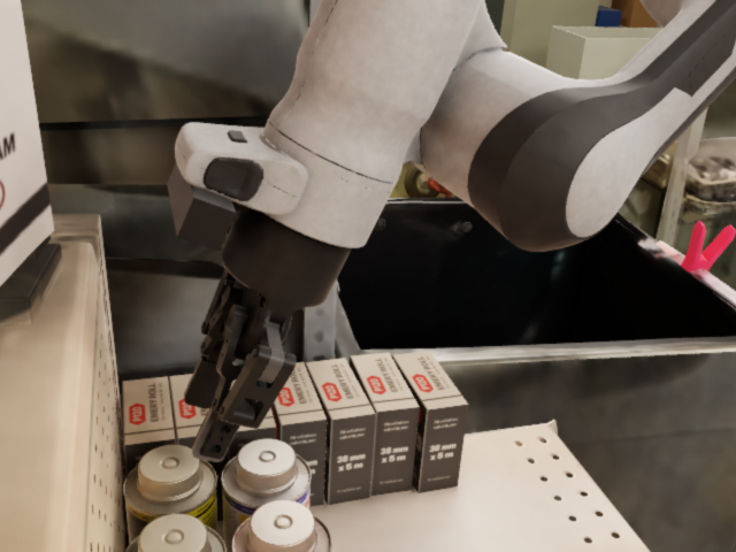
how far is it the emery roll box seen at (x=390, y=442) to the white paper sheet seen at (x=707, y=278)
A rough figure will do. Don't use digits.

twenty-three inches

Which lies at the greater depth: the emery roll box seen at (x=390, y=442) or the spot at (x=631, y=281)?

the spot at (x=631, y=281)

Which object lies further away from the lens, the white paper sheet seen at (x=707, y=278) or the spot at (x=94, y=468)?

the white paper sheet seen at (x=707, y=278)

